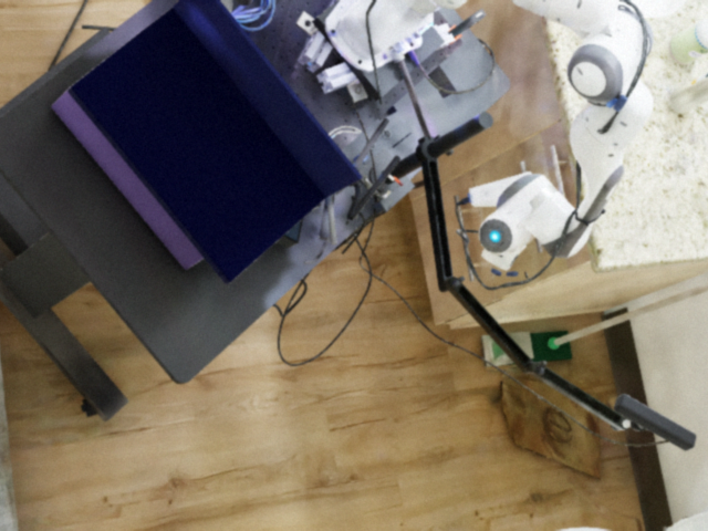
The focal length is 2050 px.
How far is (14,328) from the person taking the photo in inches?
175.50

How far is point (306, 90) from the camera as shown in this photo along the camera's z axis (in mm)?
4066

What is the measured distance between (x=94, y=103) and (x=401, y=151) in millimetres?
715

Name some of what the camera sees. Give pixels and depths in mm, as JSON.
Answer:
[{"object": "soap pump bottle", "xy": [696, 37], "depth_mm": 4274}, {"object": "spray container", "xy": [695, 95], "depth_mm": 4257}]

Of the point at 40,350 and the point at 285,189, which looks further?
the point at 40,350

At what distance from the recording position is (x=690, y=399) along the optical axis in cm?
487.2

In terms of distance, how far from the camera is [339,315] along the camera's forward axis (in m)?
4.819

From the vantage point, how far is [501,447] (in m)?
4.933

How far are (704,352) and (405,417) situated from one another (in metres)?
0.715

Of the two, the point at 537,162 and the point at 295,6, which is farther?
the point at 537,162

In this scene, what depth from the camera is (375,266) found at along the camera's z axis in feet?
16.053

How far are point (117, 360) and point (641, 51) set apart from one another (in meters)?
1.438

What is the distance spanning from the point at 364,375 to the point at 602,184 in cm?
109.5

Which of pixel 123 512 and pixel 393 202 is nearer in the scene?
pixel 393 202

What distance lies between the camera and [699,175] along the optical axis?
170.14 inches

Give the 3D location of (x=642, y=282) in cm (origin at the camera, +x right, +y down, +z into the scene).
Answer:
(66.4, 4.0, 474.2)

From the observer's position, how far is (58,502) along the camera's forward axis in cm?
441.1

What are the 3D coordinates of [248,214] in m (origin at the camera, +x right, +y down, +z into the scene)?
(-0.195, -0.095, 3.790)
